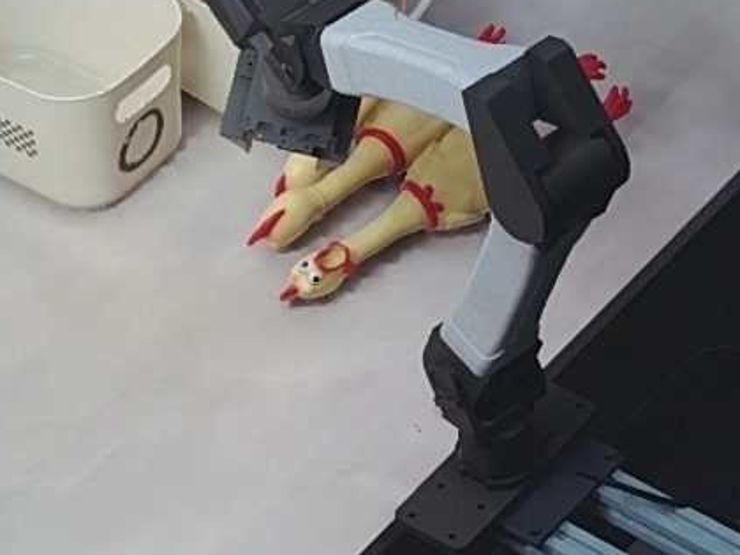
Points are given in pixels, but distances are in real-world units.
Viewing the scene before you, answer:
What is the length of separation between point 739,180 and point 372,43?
626 millimetres

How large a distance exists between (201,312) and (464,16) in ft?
1.53

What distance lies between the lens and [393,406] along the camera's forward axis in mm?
2875

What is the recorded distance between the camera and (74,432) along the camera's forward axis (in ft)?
9.39

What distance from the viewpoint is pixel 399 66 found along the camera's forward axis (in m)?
2.55

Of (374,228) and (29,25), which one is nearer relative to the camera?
(374,228)

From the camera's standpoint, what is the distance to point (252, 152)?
122.75 inches

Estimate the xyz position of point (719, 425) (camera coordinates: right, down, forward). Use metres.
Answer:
(0.294, 0.125, 2.864)

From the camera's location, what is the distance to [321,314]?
2.96 m

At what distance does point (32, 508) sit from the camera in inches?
110.28

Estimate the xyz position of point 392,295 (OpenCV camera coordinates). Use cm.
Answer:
(1.9, 1.5, 297.4)

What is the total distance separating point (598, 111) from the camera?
2490 millimetres

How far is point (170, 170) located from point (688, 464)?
582 millimetres

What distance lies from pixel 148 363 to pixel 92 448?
10.9cm

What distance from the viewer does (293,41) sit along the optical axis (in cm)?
261.9
